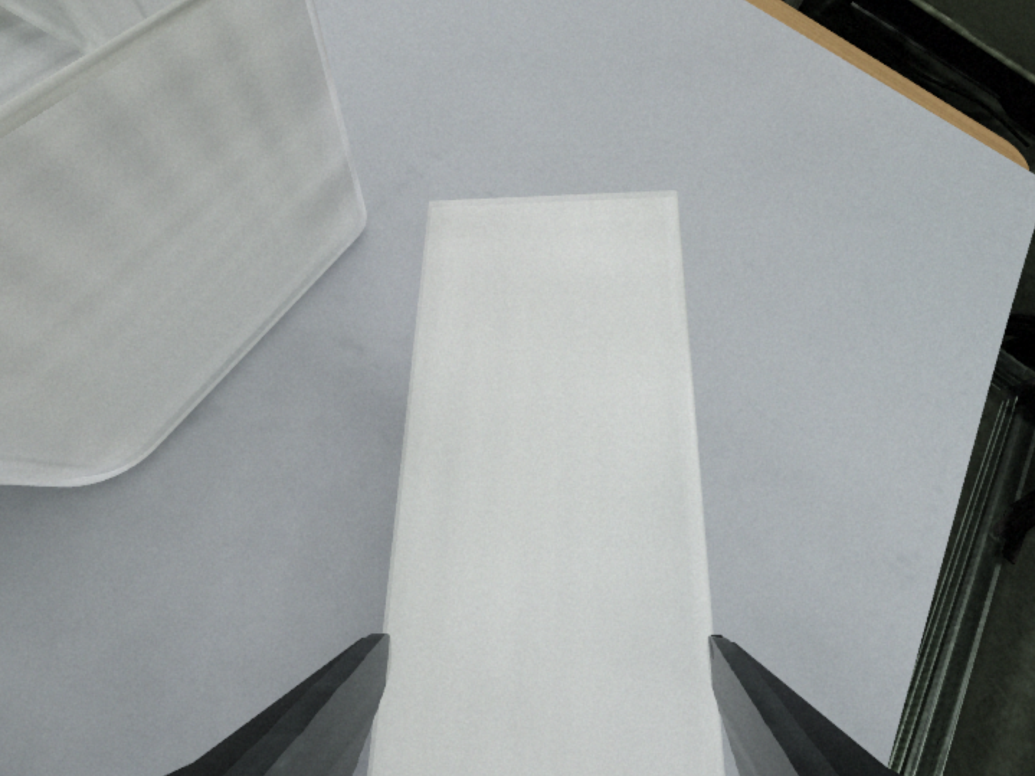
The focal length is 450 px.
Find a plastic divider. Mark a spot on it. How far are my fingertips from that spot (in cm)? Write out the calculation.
Where the fingertips would meet: at (547, 649), depth: about 7.4 cm
Plastic divider: at (494, 609), depth: about 7.4 cm
Ahead = object depth - fingertip depth = 7.4 - 7.4 = 0.0 cm
Right of the fingertips: about -0.9 cm
Down from the fingertips: about -0.7 cm
Total distance = sqrt(ahead^2 + right^2 + down^2) = sqrt(0.0^2 + (-0.9)^2 + (-0.7)^2) = 1.1 cm
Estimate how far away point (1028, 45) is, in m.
1.014
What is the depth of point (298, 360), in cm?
15.6
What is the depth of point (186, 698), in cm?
12.0
